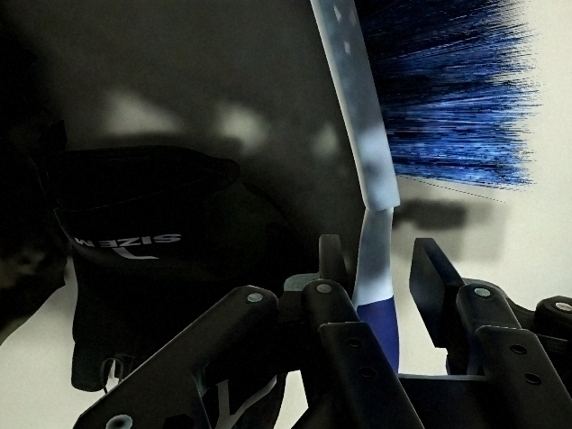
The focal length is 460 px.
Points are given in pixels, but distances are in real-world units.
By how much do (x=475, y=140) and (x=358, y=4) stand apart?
62 mm

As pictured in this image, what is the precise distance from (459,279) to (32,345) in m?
0.22

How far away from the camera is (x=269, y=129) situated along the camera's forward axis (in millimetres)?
199

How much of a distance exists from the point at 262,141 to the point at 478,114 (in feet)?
0.29

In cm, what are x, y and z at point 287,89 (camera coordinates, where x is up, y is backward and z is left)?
(5.2, -19.3, -0.1)

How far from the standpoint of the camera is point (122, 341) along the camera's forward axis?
0.22m

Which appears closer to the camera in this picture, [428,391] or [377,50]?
[428,391]

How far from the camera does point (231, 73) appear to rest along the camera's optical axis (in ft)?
0.63

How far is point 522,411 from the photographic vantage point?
78 millimetres

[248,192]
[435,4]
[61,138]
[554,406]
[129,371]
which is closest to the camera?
[554,406]

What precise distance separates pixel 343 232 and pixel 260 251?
50 millimetres

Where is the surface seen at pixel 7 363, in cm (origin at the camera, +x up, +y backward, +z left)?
(-8.1, -25.0, 15.2)

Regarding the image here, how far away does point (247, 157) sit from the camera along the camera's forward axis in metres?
0.20

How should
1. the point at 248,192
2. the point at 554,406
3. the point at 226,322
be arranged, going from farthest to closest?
the point at 248,192
the point at 226,322
the point at 554,406

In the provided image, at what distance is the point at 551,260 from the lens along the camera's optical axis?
0.21 metres

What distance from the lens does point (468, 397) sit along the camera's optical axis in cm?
9.1

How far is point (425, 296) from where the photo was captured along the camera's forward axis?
0.15m

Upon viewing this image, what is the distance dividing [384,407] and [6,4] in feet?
0.68

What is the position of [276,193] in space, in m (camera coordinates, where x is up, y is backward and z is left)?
(0.010, -0.209, 0.005)

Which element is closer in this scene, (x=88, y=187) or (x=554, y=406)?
(x=554, y=406)

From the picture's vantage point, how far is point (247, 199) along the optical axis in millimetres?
169

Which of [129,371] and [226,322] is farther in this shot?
[129,371]

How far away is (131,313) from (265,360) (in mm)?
111
